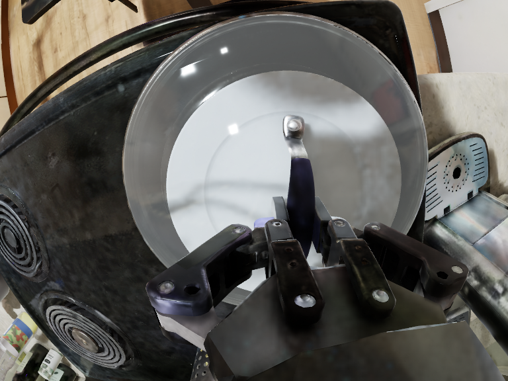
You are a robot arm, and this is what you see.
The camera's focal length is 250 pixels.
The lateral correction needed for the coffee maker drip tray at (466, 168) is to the right.
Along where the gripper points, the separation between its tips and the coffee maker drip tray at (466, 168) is 4.1 inches.
